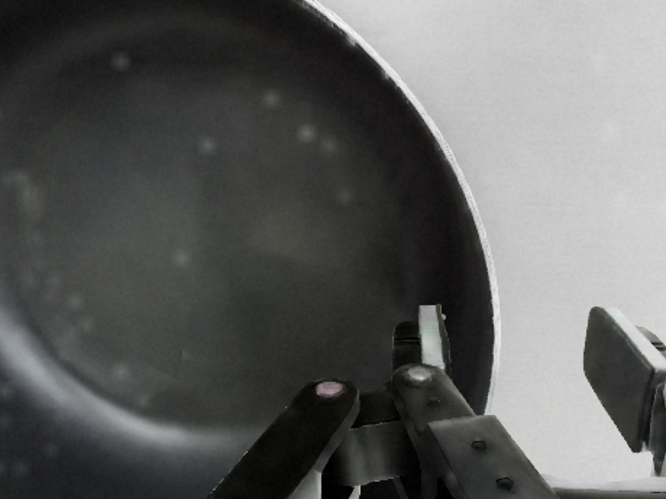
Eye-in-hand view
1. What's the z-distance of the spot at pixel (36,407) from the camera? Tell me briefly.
The range from the camera to the spot at pixel (36,407) is 0.294 m.
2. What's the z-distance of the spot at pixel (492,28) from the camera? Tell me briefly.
The range from the camera to the spot at pixel (492,28) is 0.240 m.
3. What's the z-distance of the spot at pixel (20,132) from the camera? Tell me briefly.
The range from the camera to the spot at pixel (20,132) is 0.269 m.
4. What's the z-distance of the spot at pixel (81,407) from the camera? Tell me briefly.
The range from the camera to the spot at pixel (81,407) is 0.303 m.
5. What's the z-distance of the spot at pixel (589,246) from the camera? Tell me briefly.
The range from the camera to the spot at pixel (589,246) is 0.263 m.
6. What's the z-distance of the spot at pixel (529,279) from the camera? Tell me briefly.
The range from the camera to the spot at pixel (529,279) is 0.270 m.
